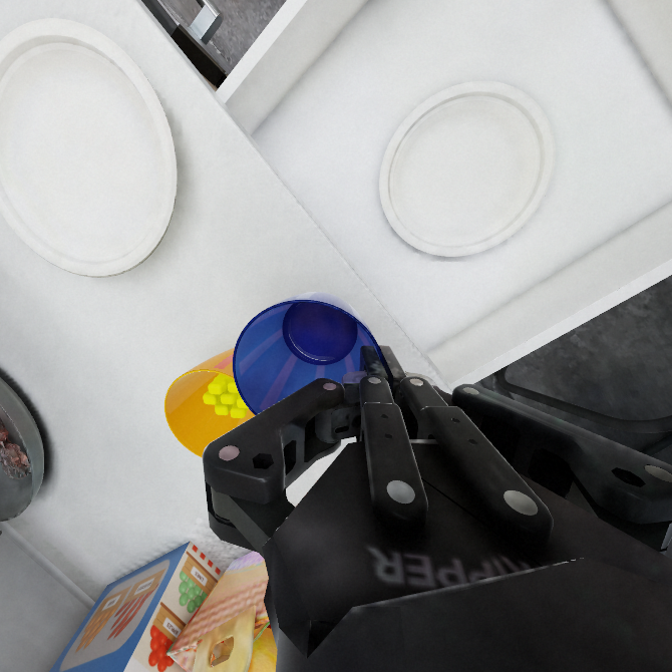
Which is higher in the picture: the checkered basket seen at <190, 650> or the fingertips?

the fingertips

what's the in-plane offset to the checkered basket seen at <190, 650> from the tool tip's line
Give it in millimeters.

155 mm to the left and 347 mm down

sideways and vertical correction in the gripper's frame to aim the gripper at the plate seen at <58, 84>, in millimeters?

235 mm to the left and 174 mm up

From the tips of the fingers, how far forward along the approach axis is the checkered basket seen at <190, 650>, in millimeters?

about 32 mm

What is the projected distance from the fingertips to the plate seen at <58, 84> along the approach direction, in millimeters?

about 112 mm

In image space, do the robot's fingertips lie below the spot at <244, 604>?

no

